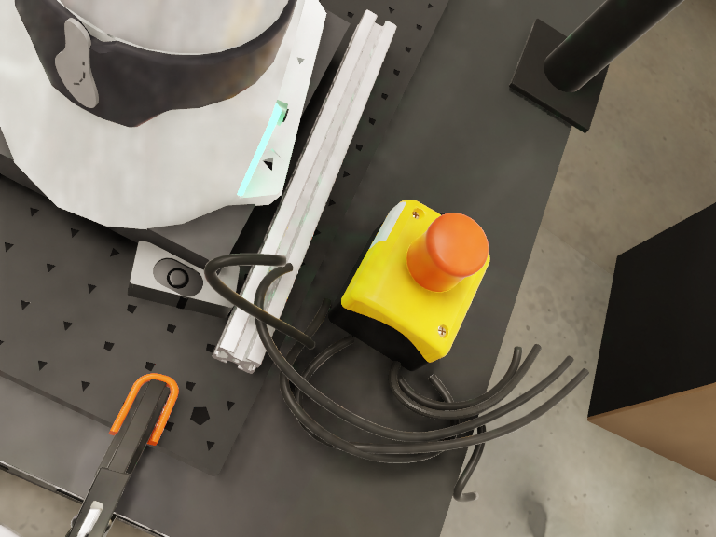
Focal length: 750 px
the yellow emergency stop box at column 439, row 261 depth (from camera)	0.41 m.
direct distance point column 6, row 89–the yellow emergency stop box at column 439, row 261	0.24 m.
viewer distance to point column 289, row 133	0.45 m.
